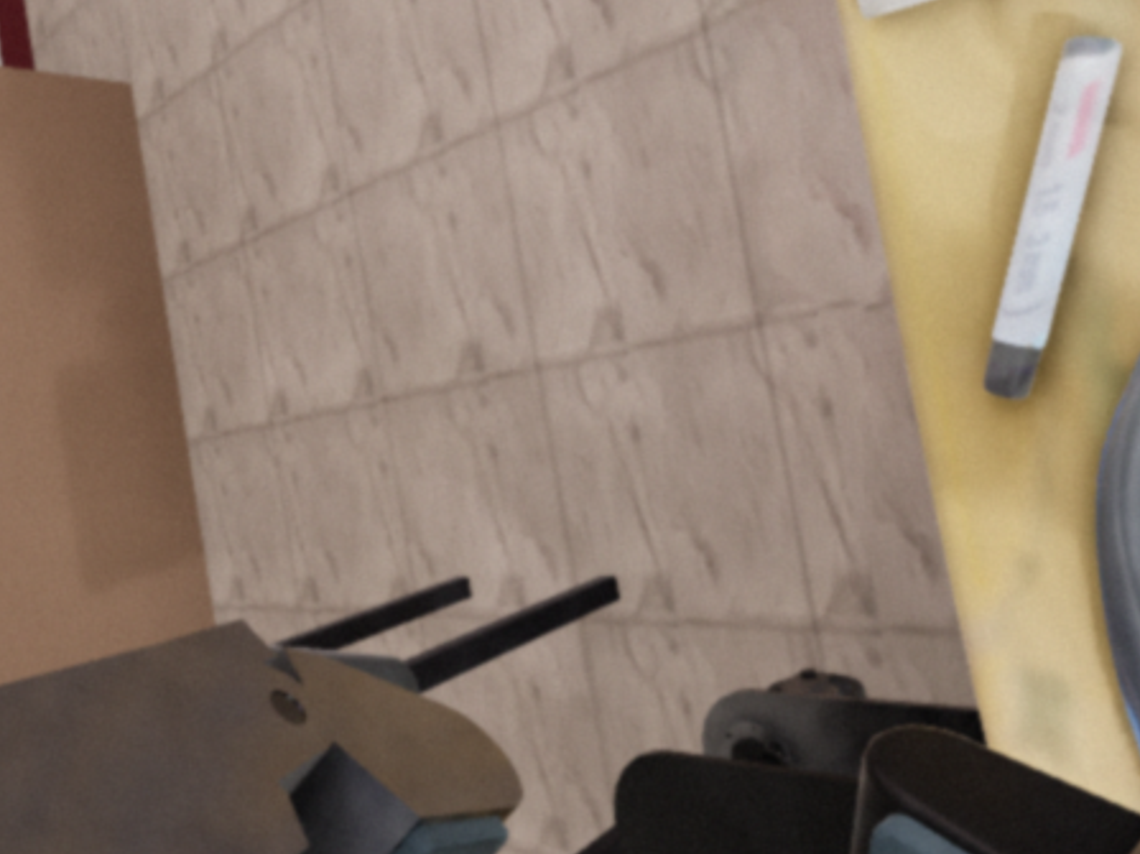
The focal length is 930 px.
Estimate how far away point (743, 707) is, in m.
1.057
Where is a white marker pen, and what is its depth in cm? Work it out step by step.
Position in the image: (1080, 105)
Endpoints: (1017, 346), (1095, 36)
Apparent size = √((1095 − 1017)² + (346 − 36)²) = 320 px
Physical size ≈ 10.3 cm
Distance from the camera = focal length × physical size / apparent size = 930 × 10.3 / 320 = 29.9 cm
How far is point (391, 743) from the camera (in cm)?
9.2
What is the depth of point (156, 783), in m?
0.062
